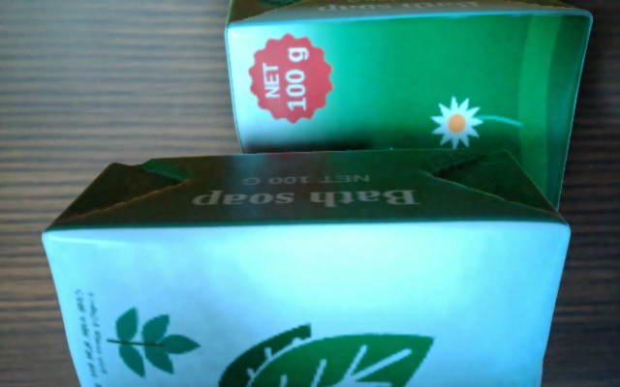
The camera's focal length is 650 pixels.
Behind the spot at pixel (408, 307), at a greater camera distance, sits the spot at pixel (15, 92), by 5.9 cm.
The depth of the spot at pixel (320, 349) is 6.9 cm.
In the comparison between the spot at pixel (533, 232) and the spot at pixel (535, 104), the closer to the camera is the spot at pixel (533, 232).
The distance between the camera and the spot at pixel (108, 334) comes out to 6.9 cm.
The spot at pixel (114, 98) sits 12.7 cm from the camera.
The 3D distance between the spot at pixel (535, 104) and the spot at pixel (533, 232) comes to 4.0 cm.
